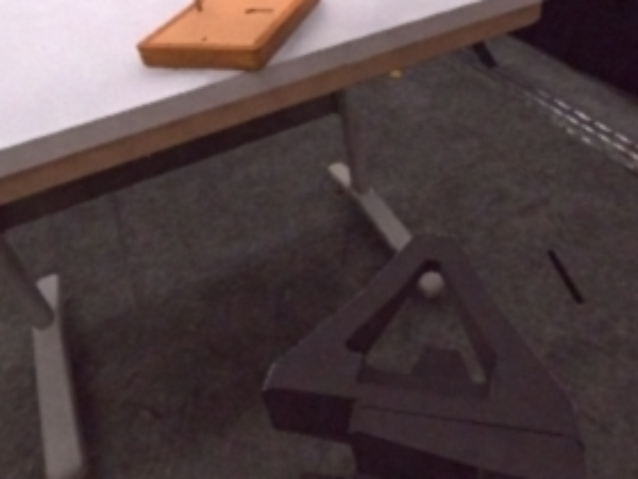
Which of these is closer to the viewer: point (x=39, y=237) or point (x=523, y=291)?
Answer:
Point (x=523, y=291)
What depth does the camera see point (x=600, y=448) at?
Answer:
88 cm
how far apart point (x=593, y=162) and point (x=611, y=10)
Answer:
55 cm
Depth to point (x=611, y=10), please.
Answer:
152 cm
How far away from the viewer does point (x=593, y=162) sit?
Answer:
139 cm
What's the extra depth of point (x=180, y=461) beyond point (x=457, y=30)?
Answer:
49 cm
